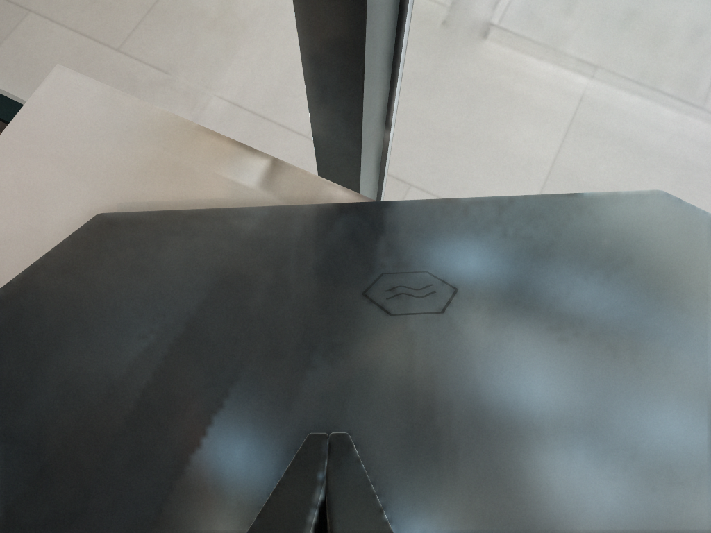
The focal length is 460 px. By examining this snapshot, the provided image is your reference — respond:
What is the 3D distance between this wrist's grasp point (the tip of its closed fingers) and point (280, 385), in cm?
5.1

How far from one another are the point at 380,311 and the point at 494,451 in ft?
0.246

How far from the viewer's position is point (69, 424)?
0.136 m

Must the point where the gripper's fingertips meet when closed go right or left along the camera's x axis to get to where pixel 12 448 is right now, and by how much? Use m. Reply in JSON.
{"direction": "left", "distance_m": 0.089}

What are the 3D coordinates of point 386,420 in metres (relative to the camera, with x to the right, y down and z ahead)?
(0.009, 0.044, 0.133)

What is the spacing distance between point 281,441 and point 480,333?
82 millimetres

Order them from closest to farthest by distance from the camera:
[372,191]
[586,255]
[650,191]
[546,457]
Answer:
[546,457], [586,255], [650,191], [372,191]

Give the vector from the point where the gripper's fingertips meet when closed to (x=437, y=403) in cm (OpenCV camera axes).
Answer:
(3.0, 0.1, 3.9)

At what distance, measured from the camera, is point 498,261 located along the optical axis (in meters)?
0.222

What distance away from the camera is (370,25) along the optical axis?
275mm

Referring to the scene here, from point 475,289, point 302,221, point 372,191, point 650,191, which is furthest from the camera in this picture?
point 372,191

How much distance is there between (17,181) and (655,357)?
396mm

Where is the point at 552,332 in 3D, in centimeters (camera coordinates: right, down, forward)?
(7.2, 2.4, 16.9)

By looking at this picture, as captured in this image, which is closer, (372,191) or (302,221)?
(302,221)

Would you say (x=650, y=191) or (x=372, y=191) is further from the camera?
(x=372, y=191)

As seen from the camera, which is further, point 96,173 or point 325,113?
point 325,113

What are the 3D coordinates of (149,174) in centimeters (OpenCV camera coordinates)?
(-14.8, -6.6, 33.5)

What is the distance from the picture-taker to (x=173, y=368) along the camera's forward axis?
157 millimetres

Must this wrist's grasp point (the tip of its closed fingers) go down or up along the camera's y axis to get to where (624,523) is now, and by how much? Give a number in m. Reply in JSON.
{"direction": "down", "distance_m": 0.018}

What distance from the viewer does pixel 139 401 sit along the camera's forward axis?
143 mm

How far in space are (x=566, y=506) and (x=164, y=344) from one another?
0.448 ft

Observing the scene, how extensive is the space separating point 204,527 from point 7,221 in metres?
0.315

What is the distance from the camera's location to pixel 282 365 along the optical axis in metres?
0.157

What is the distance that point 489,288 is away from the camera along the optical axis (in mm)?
199

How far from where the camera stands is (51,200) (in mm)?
328

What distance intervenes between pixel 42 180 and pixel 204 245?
0.173 meters

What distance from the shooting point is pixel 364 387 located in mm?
146
